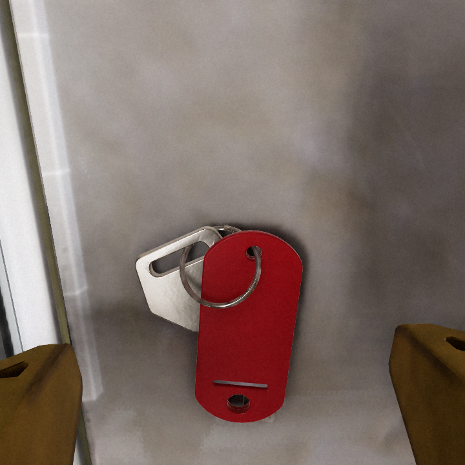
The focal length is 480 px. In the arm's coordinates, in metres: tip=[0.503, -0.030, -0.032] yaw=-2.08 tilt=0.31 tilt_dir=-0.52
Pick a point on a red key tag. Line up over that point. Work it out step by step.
Red key tag: pixel (214, 293)
Where the gripper would land: (229, 320)
Gap right in the image ≈ -0.004 m
Gap up in the image ≈ 0.007 m
Image right, in the arm's axes = (cos(yaw), sin(yaw)) = (cos(-2.08), sin(-2.08)) = (-0.487, -0.873)
Image up, in the arm's axes = (-sin(yaw), cos(yaw)) = (0.873, -0.487)
Move = gap right × image right + gap up × image up = -0.004 × (-0.487, -0.873) + 0.007 × (0.873, -0.487) = (0.008, 0.000) m
New position = tip + move = (0.503, -0.030) + (0.008, 0.000) = (0.511, -0.030) m
Distance to move = √(0.008² + 0.000²) = 0.008 m
Already lined up (within 0.02 m)? 0.008 < 0.02, so yes
